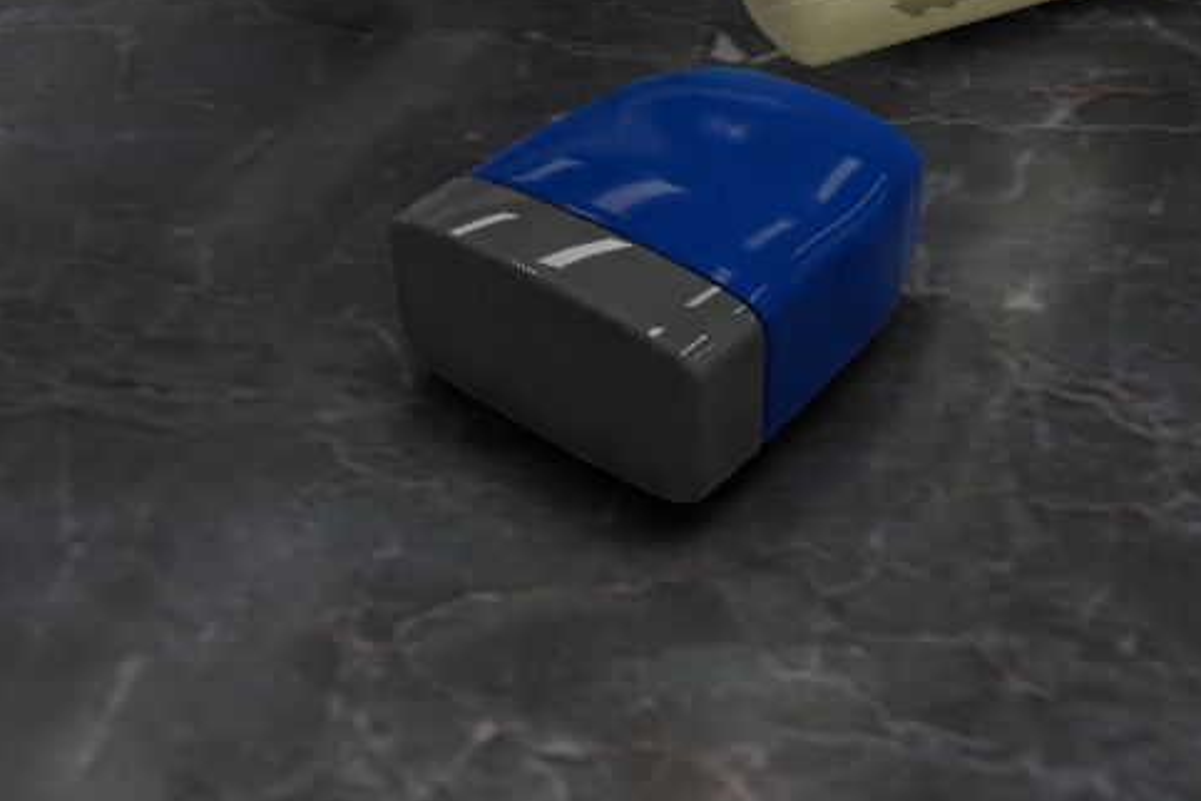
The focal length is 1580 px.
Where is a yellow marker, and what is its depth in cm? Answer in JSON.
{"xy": [869, 8], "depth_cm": 22.7}
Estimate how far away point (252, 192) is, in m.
0.212
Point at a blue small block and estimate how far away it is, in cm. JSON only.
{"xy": [677, 175], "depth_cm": 17.2}
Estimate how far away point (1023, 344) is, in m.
0.184
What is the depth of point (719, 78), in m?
0.192
